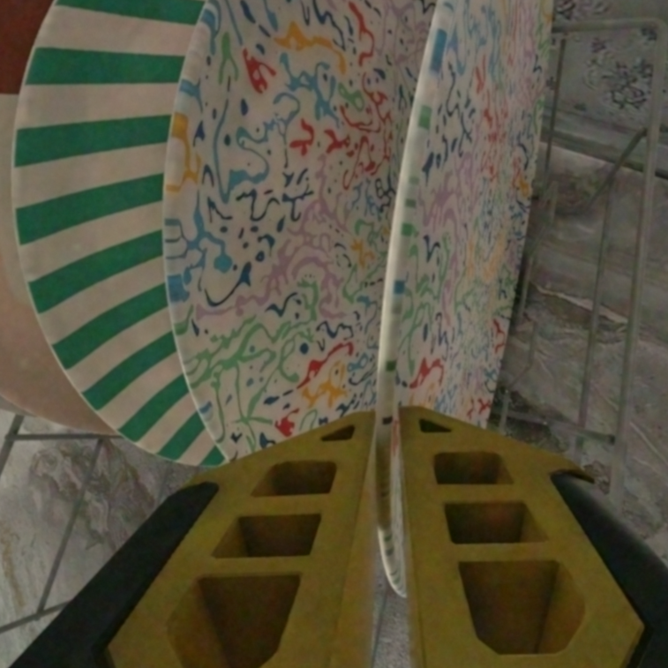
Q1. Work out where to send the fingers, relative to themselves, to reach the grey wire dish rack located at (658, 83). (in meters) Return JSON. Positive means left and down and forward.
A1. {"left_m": -0.129, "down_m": -0.057, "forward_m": 0.160}

